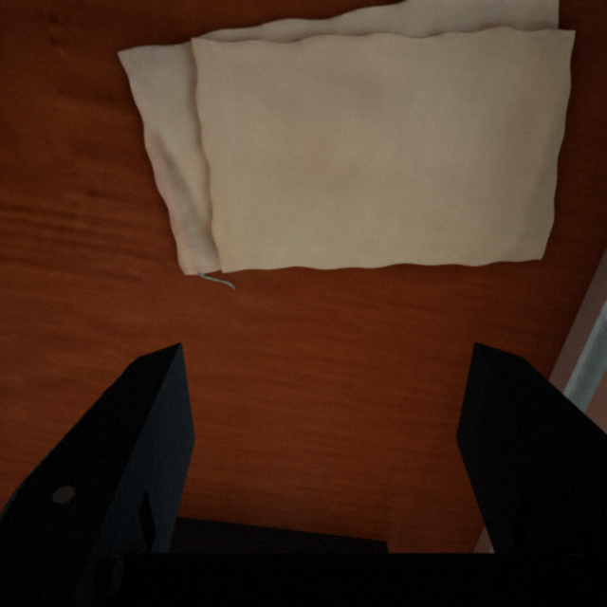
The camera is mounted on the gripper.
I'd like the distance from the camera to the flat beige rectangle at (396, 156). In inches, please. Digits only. 5.8
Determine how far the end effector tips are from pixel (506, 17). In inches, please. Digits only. 4.3
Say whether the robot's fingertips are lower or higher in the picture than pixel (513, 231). lower
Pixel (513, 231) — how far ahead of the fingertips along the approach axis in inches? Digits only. 2.7
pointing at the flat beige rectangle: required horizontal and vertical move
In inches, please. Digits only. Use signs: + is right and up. [+0.9, +1.3]
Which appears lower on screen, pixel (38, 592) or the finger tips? pixel (38, 592)
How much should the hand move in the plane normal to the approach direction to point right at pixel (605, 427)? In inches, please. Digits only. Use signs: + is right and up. [+3.5, -1.7]
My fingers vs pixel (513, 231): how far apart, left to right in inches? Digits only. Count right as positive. +2.4
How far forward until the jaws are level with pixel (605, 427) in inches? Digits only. 1.4
